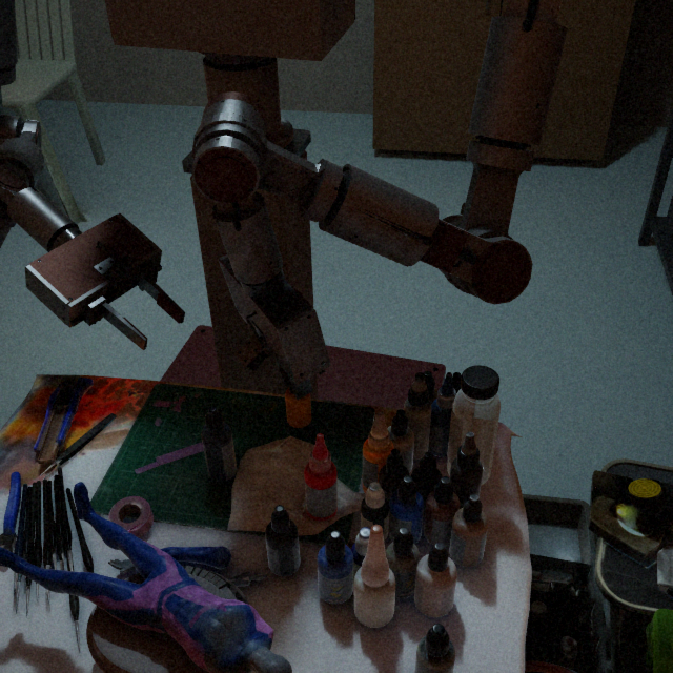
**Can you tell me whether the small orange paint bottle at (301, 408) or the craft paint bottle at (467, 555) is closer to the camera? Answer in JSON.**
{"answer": "craft paint bottle"}

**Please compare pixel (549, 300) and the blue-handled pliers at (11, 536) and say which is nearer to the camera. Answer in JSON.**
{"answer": "blue-handled pliers at (11, 536)"}

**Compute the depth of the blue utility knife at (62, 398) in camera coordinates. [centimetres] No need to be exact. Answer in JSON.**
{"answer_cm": 99}

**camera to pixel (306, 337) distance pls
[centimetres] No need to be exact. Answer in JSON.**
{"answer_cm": 79}

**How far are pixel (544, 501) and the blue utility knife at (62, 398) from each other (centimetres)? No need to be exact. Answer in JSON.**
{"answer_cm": 109}

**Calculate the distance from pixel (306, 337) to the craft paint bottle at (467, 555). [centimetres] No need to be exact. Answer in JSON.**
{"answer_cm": 28}

